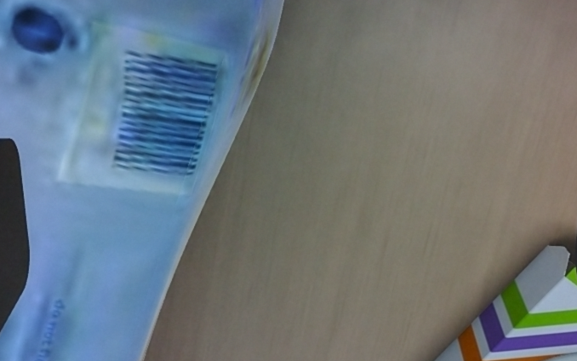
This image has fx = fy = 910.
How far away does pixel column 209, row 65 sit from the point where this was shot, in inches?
7.5 inches
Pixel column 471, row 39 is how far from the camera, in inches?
11.1 inches
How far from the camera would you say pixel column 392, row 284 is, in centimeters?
31.4 centimeters
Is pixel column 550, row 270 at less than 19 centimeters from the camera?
Nope
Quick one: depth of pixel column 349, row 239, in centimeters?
30.8 centimeters
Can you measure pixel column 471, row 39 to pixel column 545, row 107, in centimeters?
3.3 centimeters
